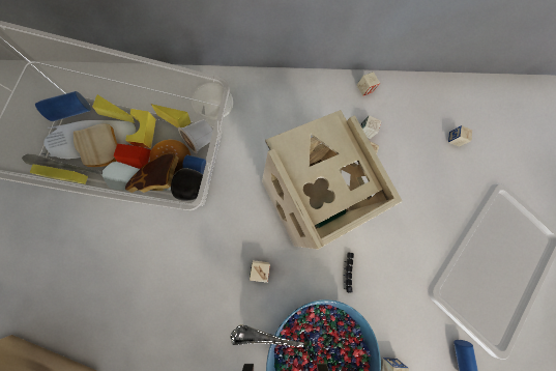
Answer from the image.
object width the wooden shape sorter cube at (299, 175) (centimeters): 18
shallower of the wooden shape sorter cube at (299, 175) and the translucent container lid at (507, 258): wooden shape sorter cube
